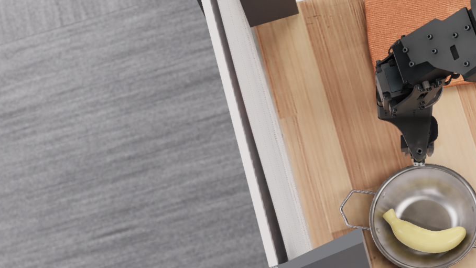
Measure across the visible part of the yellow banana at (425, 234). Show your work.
Physical size ≈ 6.3 cm
Endpoints: (390, 225), (459, 243)
Size in pixels = √((459 − 390)² + (243 − 225)²) = 71 px
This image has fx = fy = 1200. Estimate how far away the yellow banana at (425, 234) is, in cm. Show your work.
Depth = focal length × physical size ÷ size in pixels = 1200 × 6.3 ÷ 71 = 106.5 cm
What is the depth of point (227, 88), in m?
0.730
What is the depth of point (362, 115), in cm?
114.2
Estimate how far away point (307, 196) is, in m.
1.126
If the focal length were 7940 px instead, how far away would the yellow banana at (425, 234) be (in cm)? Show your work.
Depth = focal length × physical size ÷ size in pixels = 7940 × 6.3 ÷ 71 = 704.5 cm
